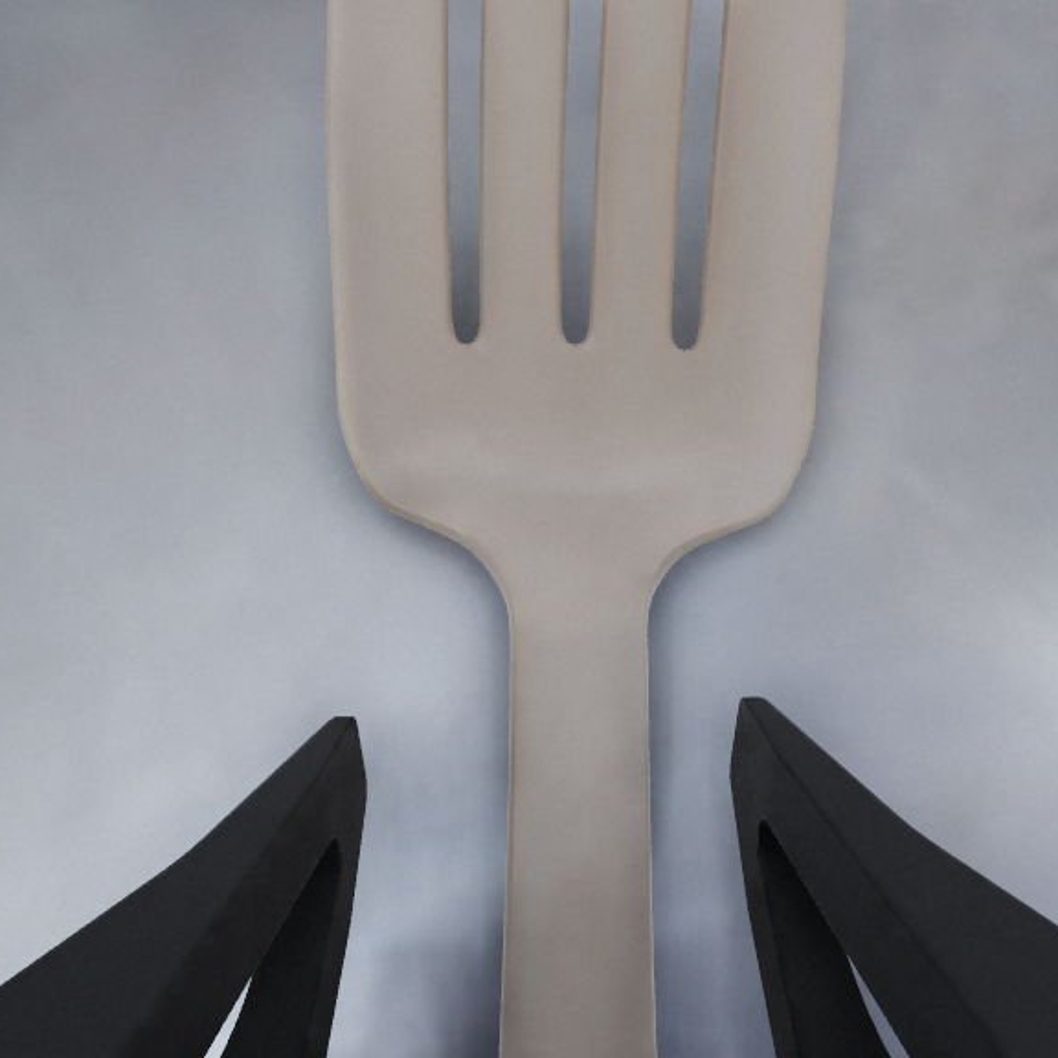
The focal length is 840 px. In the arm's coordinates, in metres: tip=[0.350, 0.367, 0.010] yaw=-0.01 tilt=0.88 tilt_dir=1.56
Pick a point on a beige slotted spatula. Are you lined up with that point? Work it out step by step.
Beige slotted spatula: at (676, 452)
Spot straight below the gripper: (546, 745)
Offset right in the picture ≈ 0.021 m
Offset up in the picture ≈ 0.046 m
Picture right, in the arm's axes = (cos(yaw), sin(yaw)) = (cos(-0.01), sin(-0.01)) = (1.000, -0.010)
Picture up, in the arm's axes = (-sin(yaw), cos(yaw)) = (0.010, 1.000)
Move = offset right × picture right + offset up × picture up = 0.021 × (1.000, -0.010) + 0.046 × (0.010, 1.000) = (0.021, 0.046) m
Goal = tip + move = (0.350, 0.367) + (0.021, 0.046) = (0.371, 0.413) m
Distance to move = √(0.021² + 0.046²) = 0.051 m
Lined up (within 0.02 m)? 0.051 ≥ 0.02, so no
